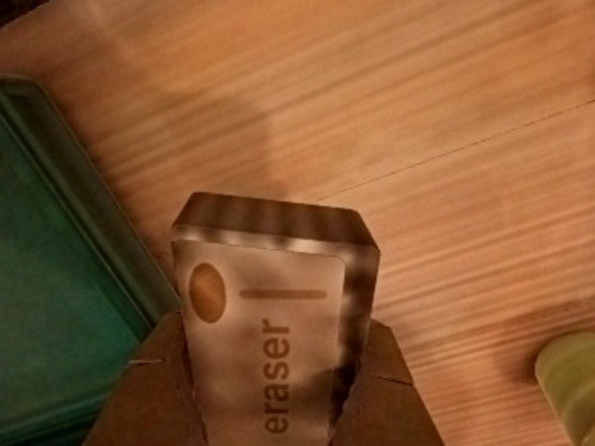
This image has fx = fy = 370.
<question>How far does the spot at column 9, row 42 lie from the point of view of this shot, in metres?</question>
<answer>It's 0.192 meters away.</answer>
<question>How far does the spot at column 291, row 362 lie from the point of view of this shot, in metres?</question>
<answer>It's 0.124 meters away.</answer>
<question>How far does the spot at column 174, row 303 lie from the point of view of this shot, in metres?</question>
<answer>It's 0.239 meters away.</answer>
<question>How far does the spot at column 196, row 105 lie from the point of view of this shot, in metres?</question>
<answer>It's 0.211 meters away.</answer>
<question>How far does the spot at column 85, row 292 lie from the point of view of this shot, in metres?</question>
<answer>It's 0.248 meters away.</answer>
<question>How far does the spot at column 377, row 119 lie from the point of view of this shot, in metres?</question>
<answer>It's 0.221 meters away.</answer>
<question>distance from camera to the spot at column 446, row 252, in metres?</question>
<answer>The spot at column 446, row 252 sits about 0.257 meters away.</answer>
